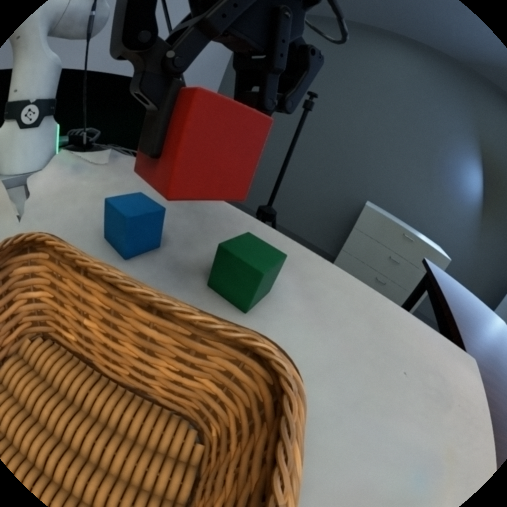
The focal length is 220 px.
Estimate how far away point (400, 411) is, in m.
0.14
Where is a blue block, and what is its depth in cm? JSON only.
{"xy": [136, 229], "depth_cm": 19.6}
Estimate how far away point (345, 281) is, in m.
0.32
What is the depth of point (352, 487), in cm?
8.0
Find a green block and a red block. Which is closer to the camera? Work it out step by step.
Green block: at (249, 261), depth ≈ 18.4 cm
Red block: at (196, 159), depth ≈ 8.7 cm
Compare the depths: 8.7 < 18.4
Closer to the camera: red block
